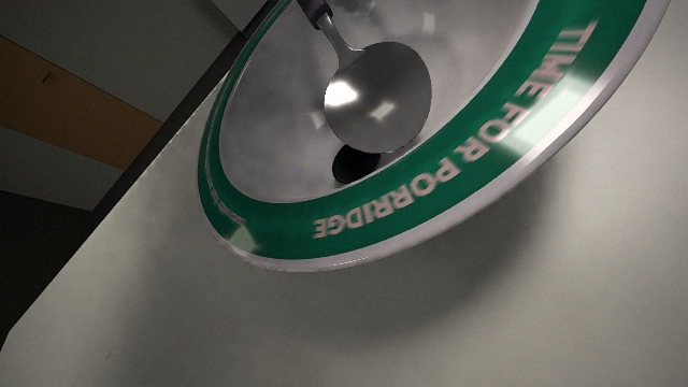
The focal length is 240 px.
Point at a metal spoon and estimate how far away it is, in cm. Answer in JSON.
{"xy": [361, 111], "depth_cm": 10.2}
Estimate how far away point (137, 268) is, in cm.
22.1
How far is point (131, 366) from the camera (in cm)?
16.6
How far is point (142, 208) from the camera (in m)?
0.276
